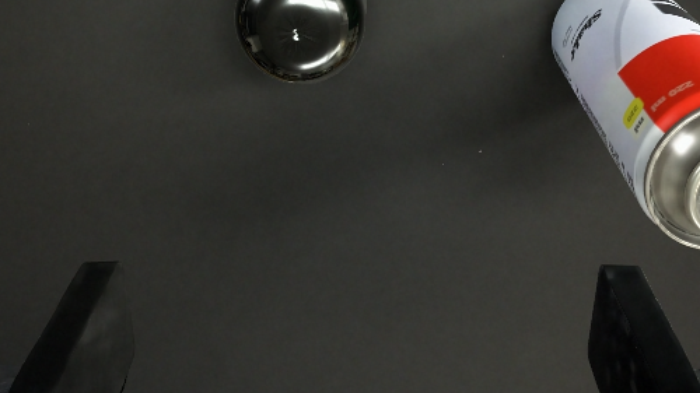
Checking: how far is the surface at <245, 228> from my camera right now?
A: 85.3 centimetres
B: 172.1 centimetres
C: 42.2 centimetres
C

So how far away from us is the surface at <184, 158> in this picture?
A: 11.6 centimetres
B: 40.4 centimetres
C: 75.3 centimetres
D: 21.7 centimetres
B

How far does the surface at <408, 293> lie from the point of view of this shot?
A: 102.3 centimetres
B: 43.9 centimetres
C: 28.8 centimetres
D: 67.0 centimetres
B

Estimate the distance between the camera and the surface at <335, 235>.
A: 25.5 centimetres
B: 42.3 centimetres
B

